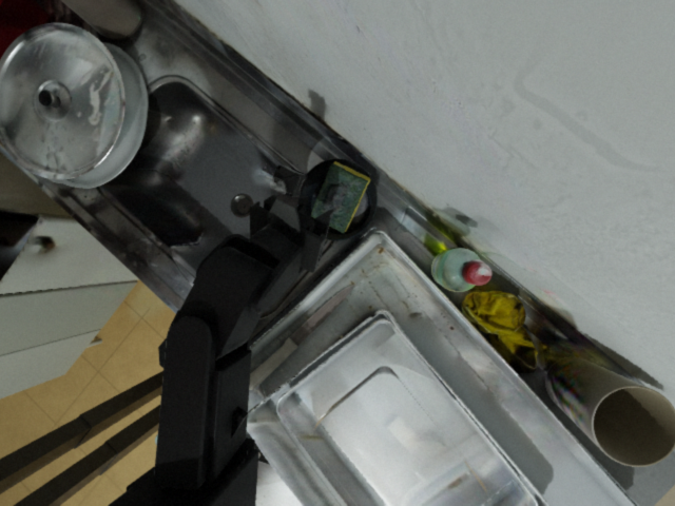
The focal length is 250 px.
Input: What distance is the silver metal lid near (77, 75) from the camera at, in millimetres?
Output: 556
Input: Which one's further back, the clear plastic container near (354, 432) or the point at (61, 246)?
Output: point at (61, 246)
Input: quick q: the open cylindrical container near (645, 435) under 200 mm from the cam?
Output: no
